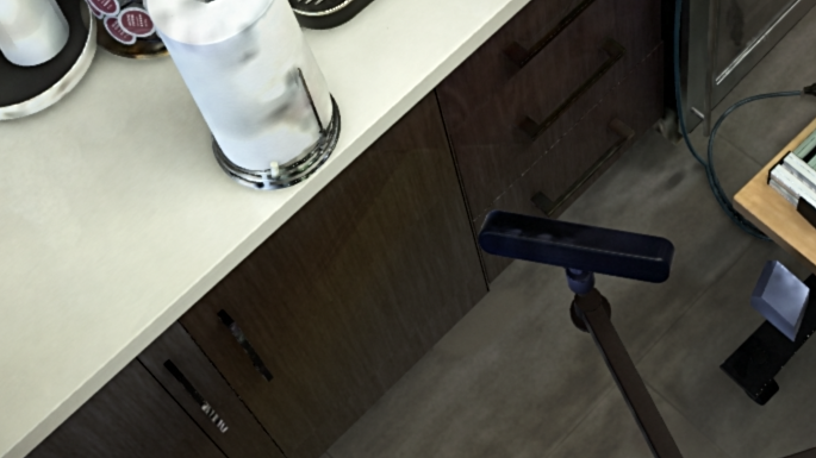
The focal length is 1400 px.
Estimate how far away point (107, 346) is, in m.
1.663
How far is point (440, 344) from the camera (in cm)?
251.3
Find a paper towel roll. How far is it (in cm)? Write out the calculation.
Pixel: (232, 63)
Opposite edges: (184, 80), (296, 19)
Size in the image = √((296 − 184)² + (80 − 19)²) = 128 px
Real size ≈ 14.2 cm
Depth = focal length × real size ÷ size in the image = 1400 × 14.2 ÷ 128 = 155.3 cm
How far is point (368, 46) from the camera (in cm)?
184.0
